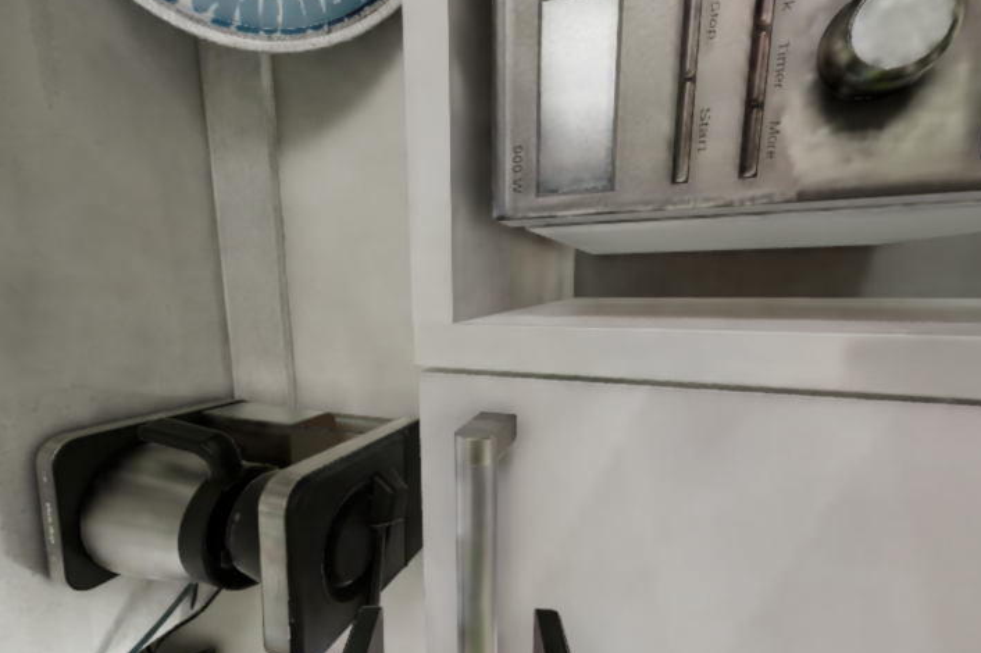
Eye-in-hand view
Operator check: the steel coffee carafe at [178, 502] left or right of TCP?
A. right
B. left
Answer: B.
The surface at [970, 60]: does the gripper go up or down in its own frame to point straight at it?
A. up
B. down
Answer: A.
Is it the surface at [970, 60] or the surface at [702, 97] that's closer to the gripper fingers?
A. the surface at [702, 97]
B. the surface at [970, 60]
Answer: A.
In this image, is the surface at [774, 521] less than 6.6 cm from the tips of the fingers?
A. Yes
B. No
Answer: B.
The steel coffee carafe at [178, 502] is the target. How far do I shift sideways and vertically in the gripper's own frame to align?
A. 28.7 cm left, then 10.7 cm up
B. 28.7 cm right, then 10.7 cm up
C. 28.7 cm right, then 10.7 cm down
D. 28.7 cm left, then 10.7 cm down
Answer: D.
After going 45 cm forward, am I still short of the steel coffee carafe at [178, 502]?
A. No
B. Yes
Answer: A.
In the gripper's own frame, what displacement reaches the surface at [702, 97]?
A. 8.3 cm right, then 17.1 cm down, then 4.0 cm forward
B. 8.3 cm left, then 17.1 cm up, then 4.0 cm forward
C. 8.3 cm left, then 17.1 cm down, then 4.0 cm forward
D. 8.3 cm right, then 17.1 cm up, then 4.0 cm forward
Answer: D.
